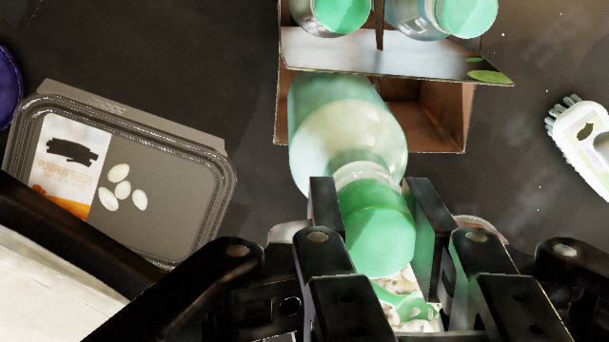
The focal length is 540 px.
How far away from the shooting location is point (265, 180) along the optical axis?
44.7 cm

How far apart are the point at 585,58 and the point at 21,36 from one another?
42.4 cm

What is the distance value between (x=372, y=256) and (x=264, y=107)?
28.3 cm

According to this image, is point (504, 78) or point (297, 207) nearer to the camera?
point (504, 78)

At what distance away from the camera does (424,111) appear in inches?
15.73

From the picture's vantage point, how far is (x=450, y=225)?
138mm

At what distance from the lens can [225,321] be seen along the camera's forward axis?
0.122m

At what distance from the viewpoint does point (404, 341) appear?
9.7cm

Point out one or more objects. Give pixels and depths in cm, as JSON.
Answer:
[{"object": "seed", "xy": [116, 174], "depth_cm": 43.1}]

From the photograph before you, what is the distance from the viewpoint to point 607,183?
1.399ft

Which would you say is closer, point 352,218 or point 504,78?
point 352,218

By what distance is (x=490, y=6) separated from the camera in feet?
0.778

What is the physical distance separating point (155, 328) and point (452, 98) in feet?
0.936

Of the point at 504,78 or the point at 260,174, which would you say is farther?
the point at 260,174

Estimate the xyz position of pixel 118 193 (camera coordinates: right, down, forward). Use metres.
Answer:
(-0.150, 0.018, 0.438)

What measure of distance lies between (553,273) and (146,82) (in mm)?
354

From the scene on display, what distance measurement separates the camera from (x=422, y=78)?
24.8 centimetres

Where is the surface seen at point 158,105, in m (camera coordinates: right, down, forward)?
(-0.113, -0.050, 0.421)
